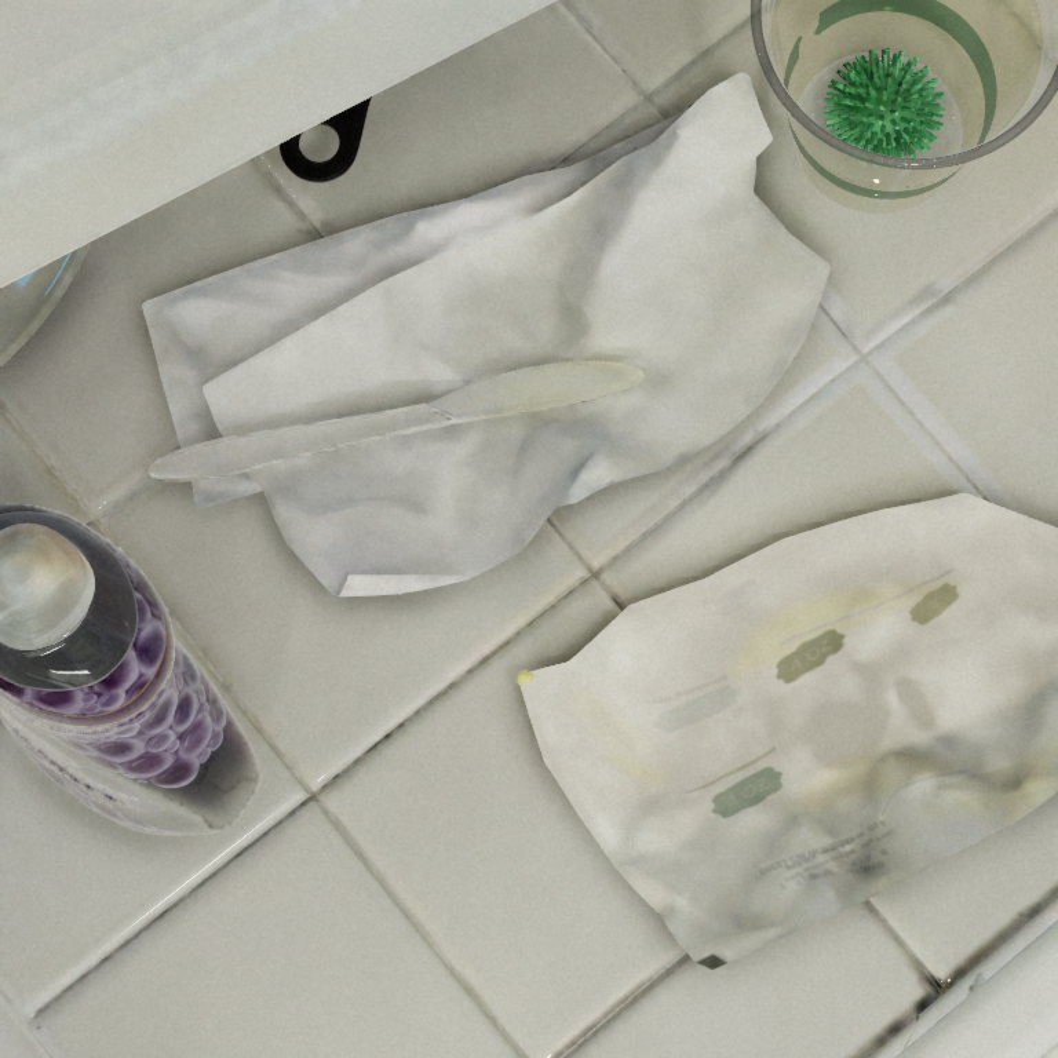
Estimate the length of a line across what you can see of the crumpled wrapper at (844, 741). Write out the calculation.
Physical size ≈ 11.1 cm
Opposite edges: (758, 551), (907, 878)
Size in pixels = sqrt((907 - 758)^2 + (878 - 551)^2) = 359 px
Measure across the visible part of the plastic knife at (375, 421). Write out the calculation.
Physical size ≈ 15.6 cm
Opposite edges: (148, 468), (638, 367)
Size in pixels = sqrt((638 - 148)^2 + (468 - 367)^2) = 500 px
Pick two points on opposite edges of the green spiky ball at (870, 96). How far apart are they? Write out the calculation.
Physical size ≈ 3.8 cm
Opposite edges: (828, 86), (943, 115)
Size in pixels = sqrt((943 - 828)^2 + (115 - 86)^2) = 119 px
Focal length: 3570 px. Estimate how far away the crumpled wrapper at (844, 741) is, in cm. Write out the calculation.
Distance from the camera = focal length * physical size / size in pixels = 3570 * 11.1 / 359 = 110.4 cm
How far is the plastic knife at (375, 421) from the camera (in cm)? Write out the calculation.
Distance from the camera = focal length * physical size / size in pixels = 3570 * 15.6 / 500 = 111.4 cm
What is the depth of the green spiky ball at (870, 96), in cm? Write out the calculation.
Distance from the camera = focal length * physical size / size in pixels = 3570 * 3.8 / 119 = 114.0 cm
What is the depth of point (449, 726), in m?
1.10
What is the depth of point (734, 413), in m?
1.12
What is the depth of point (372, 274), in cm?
112.6
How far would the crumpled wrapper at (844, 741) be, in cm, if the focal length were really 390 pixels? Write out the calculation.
Distance from the camera = focal length * physical size / size in pixels = 390 * 11.1 / 359 = 12.1 cm
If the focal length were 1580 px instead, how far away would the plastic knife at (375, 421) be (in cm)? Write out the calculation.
Distance from the camera = focal length * physical size / size in pixels = 1580 * 15.6 / 500 = 49.3 cm
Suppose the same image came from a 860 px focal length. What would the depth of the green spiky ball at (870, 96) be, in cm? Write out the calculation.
Distance from the camera = focal length * physical size / size in pixels = 860 * 3.8 / 119 = 27.5 cm
